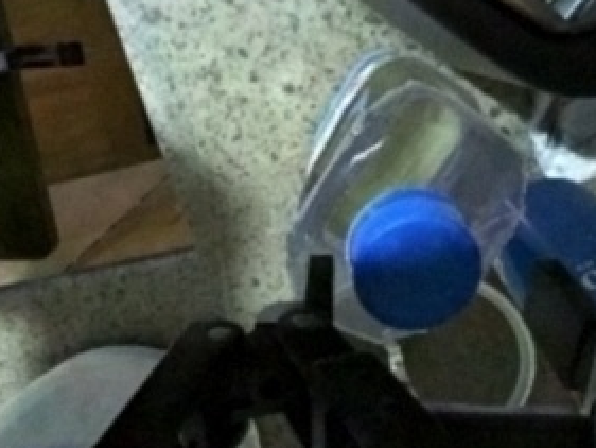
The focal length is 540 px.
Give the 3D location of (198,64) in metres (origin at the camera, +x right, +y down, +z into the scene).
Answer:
(-0.074, -0.116, 0.422)

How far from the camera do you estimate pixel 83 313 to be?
503 millimetres

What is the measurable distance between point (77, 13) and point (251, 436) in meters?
1.04

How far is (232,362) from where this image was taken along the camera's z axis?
11.2cm

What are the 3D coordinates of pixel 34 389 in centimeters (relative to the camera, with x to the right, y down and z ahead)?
(-21.3, 13.6, 43.6)

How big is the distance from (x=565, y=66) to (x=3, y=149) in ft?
1.61

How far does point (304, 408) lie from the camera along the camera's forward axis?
0.414 ft

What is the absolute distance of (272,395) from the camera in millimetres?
121

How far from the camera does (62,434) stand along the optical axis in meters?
0.37

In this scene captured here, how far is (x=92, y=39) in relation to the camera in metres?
1.22

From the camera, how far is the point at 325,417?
0.323ft

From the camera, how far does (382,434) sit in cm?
8.0

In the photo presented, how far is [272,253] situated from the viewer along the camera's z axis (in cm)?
46.9

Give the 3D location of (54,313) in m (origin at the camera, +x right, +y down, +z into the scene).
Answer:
(-0.226, 0.085, 0.506)

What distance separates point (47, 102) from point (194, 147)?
0.98 m
